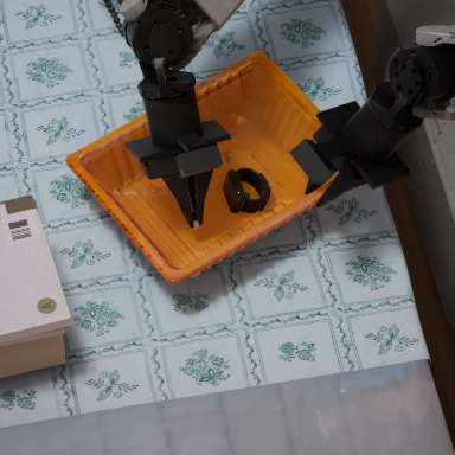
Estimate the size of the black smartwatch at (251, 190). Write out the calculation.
Actual size: about 5.5 cm
Opposite edges: (222, 190), (271, 190)
Size in the image = 271 - 222 = 49 px
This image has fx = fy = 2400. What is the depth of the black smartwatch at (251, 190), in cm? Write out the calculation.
Depth = focal length * actual size / size in the image = 2400 * 5.5 / 49 = 269.4 cm
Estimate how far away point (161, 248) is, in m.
2.63
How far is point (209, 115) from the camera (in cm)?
270.3
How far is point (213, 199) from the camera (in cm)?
266.9
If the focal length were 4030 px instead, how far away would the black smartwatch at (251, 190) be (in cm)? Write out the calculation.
Depth = focal length * actual size / size in the image = 4030 * 5.5 / 49 = 452.3 cm
